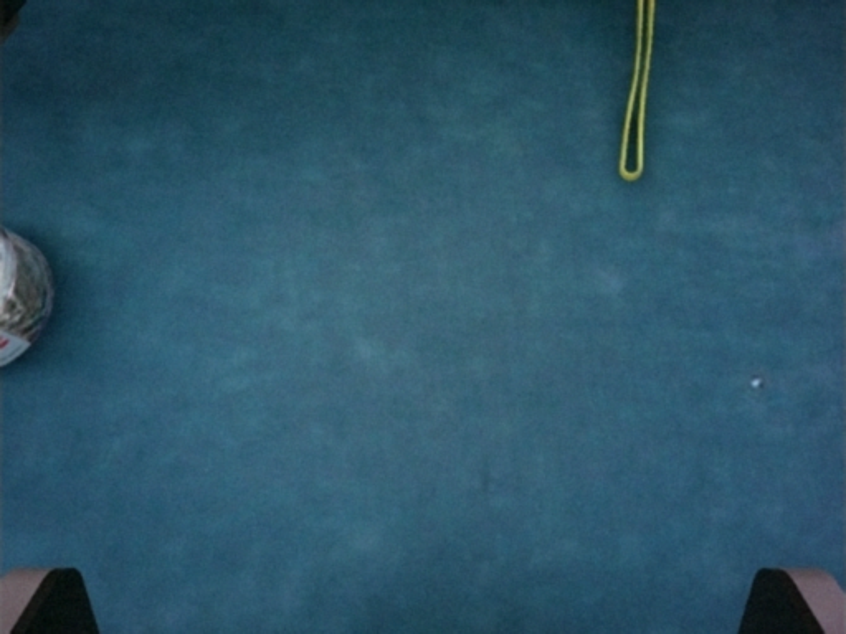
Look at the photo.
Prompt: Left or right: where is the surface at column 828, row 136 relative to the jaws?
Response: right

Prompt: Quick check: fingertips to the surface at column 68, row 337, along the approach axis, how far?
Response: around 172 mm

Prompt: From the fingertips, how far forward (along the gripper axis) is the surface at column 828, row 136?
Response: around 230 mm

Prompt: From the wrist camera view, is the surface at column 68, row 337 on the gripper's left side? Return a boolean.
Response: true

Prompt: How far is the surface at column 412, row 212 from my fingertips?
Response: around 208 mm

